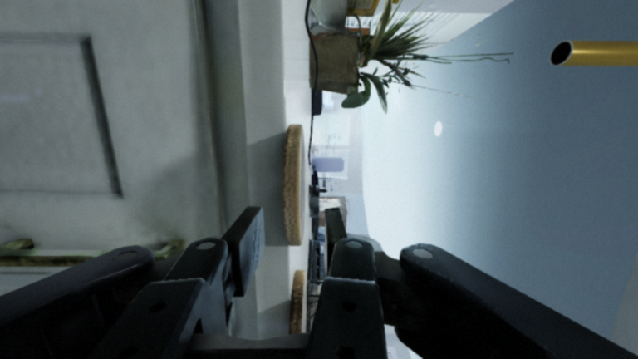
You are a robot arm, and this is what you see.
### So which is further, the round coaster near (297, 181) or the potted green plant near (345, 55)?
potted green plant

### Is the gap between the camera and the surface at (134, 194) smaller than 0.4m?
yes

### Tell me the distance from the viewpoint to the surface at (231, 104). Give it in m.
0.207

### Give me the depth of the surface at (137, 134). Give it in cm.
19.1

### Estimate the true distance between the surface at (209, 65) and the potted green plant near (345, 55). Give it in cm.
60.2

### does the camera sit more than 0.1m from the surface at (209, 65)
yes

